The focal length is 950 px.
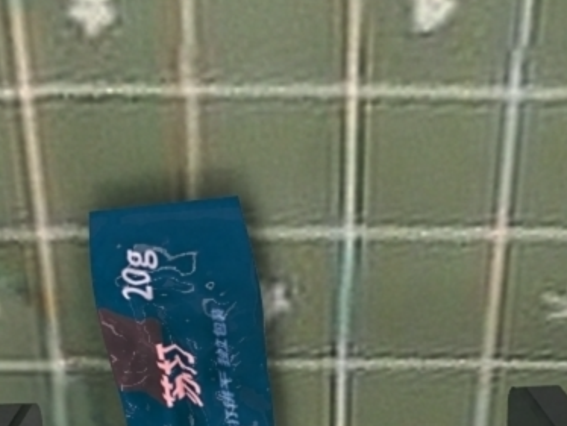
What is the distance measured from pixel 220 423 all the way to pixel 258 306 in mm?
45

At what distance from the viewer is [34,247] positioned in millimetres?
313

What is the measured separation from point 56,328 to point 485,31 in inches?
6.75

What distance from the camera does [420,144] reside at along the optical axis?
30.1 cm

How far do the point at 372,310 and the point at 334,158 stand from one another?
0.06m

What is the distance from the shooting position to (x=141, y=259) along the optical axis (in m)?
0.30

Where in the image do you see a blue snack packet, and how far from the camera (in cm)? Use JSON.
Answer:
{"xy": [191, 417], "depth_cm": 33.1}

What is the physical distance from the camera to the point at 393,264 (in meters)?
0.32

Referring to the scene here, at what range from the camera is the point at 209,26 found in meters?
0.28

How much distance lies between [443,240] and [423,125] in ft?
0.13

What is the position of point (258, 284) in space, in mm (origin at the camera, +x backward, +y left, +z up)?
(-309, 8, -23)

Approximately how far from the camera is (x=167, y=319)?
1.012ft

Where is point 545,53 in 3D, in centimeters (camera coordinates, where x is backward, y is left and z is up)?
(-29.0, -7.9, 4.8)

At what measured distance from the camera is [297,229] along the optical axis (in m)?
0.31

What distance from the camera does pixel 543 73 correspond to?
29.2cm
